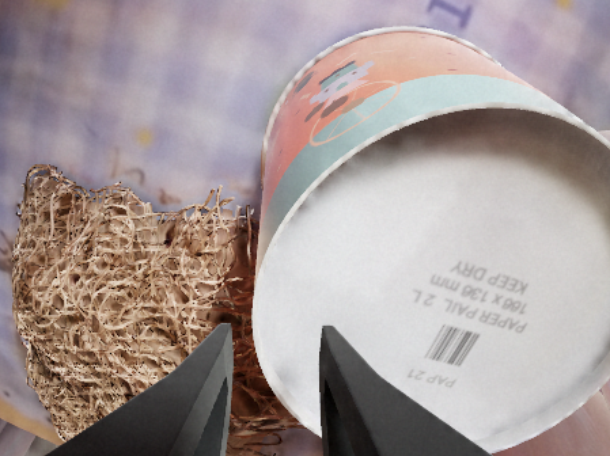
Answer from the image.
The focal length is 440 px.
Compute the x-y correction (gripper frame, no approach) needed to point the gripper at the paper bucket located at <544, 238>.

right by 7.6 cm / up by 3.0 cm

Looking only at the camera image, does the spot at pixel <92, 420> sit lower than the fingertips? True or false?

true

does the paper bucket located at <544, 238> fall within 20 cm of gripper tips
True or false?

true

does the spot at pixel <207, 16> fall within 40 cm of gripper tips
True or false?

true

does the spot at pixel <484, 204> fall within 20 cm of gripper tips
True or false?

true

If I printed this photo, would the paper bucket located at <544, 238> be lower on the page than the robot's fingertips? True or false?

false

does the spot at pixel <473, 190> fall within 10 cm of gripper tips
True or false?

true

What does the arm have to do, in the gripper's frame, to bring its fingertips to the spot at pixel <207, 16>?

left by 3.8 cm / up by 8.6 cm / forward by 14.8 cm

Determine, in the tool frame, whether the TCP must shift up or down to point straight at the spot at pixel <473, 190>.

up

